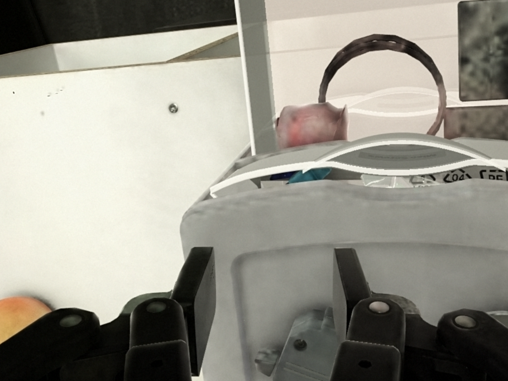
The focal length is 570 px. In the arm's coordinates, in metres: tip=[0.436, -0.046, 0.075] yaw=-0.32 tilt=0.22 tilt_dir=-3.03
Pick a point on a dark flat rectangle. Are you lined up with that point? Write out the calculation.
Dark flat rectangle: at (484, 36)
Where the gripper would land: (298, 217)
Gap right in the picture ~ 0.076 m
Gap up in the picture ~ 0.059 m
Picture right, in the arm's axes = (cos(yaw), sin(yaw)) = (cos(-0.32), sin(-0.32)) = (0.949, -0.315)
Picture up, in the arm's axes = (-sin(yaw), cos(yaw)) = (0.315, 0.949)
Move = gap right * picture right + gap up * picture up = 0.076 * (0.949, -0.315) + 0.059 * (0.315, 0.949) = (0.091, 0.032) m
New position = tip + move = (0.436, -0.046) + (0.091, 0.032) = (0.527, -0.014) m
Length of the move = sqrt(0.091**2 + 0.032**2) = 0.096 m
Lined up (within 0.02 m)? 0.096 >= 0.02, so no
